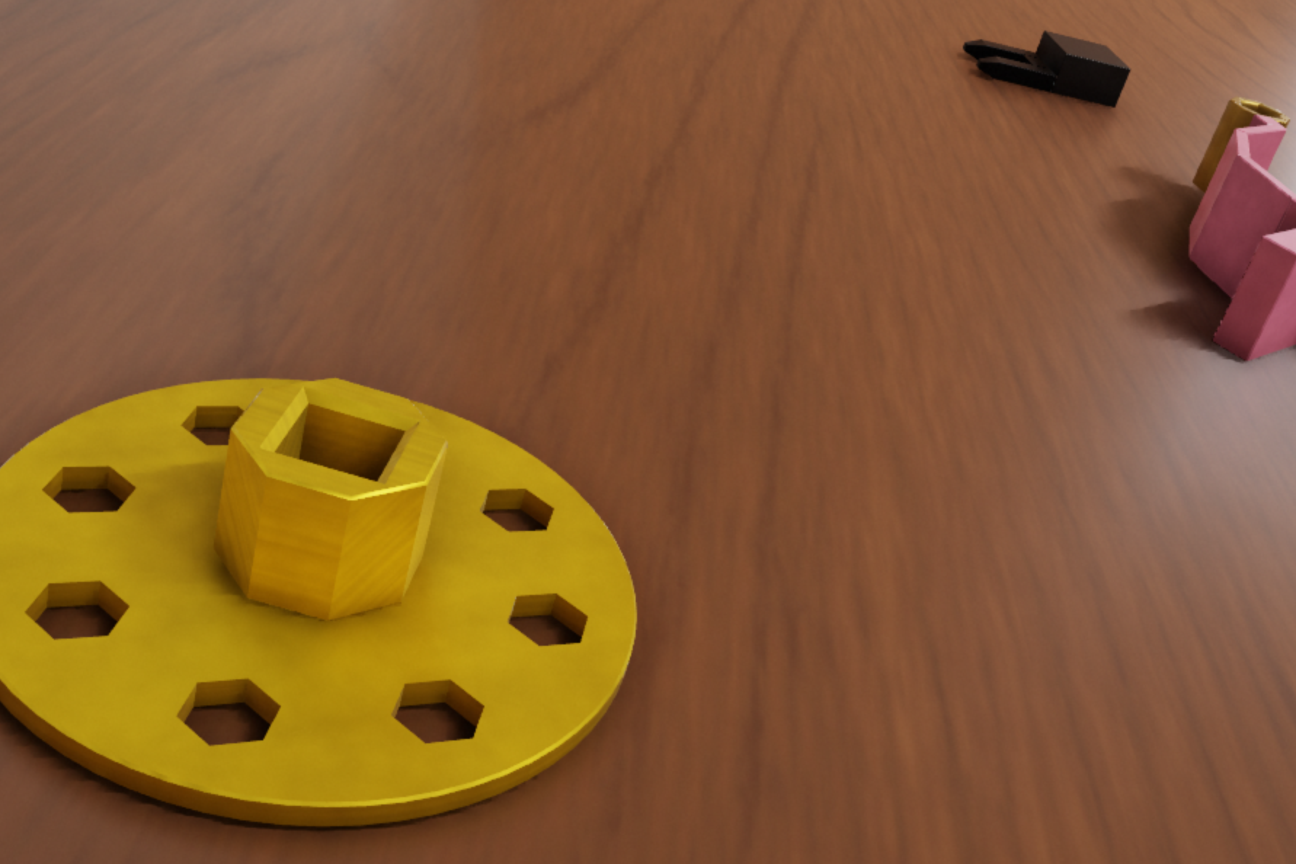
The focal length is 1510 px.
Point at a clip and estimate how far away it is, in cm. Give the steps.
Pixel: (1056, 54)
Endpoints: (964, 42), (1125, 80)
Span in pixels = sqrt((1125 - 964)^2 + (80 - 42)^2) = 165 px
Actual span: about 4.6 cm
Depth = focal length * actual span / span in pixels = 1510 * 4.6 / 165 = 42.1 cm
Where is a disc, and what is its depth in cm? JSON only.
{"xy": [317, 509], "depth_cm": 14.4}
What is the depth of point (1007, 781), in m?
0.163
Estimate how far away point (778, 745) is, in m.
0.158
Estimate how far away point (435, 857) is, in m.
0.133
